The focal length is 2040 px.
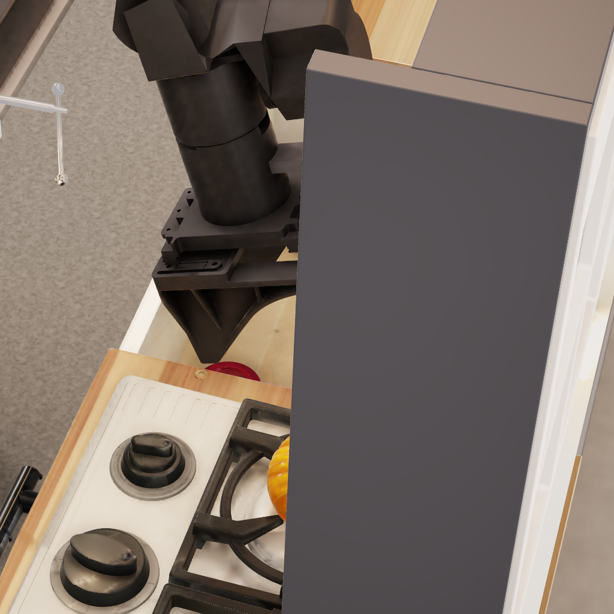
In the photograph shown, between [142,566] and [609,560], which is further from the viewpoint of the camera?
[609,560]

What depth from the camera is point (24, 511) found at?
47.27 inches

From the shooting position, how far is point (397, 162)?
617 millimetres

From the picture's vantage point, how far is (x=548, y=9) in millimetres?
625

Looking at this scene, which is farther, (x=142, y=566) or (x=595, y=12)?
(x=142, y=566)

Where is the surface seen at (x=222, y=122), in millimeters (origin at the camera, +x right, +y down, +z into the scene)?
(-49, -106, 1165)

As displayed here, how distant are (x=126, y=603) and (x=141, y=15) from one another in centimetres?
31.7

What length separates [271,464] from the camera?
110.1 centimetres

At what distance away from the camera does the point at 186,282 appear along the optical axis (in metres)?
1.209

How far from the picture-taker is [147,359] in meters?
1.231

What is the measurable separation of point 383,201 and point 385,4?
34.65 inches

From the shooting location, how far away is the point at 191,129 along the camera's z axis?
3.840 ft

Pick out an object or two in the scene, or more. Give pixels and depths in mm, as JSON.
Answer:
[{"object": "knob", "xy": [157, 470], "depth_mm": 1139}]

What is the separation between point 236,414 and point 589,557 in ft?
2.301

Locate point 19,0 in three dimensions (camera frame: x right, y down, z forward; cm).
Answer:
(-19.7, -21.0, 139.7)

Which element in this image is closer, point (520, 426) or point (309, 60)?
point (520, 426)

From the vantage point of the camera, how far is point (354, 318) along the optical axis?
669 millimetres

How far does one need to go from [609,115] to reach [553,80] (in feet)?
0.197
